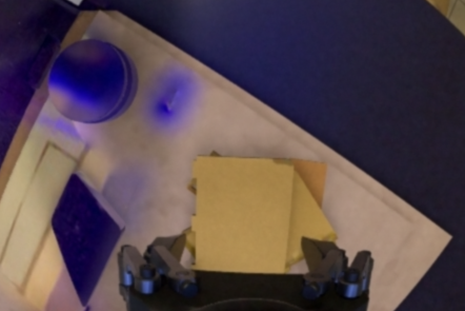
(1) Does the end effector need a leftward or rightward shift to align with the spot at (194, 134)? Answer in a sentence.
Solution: I'm going with left.
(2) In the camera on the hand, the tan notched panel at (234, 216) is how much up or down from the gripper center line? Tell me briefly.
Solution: Should be 0.5 in up.
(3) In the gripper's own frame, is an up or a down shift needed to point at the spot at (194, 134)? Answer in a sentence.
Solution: It's up.
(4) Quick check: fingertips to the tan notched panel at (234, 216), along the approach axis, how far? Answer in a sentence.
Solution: It's 0.6 in.
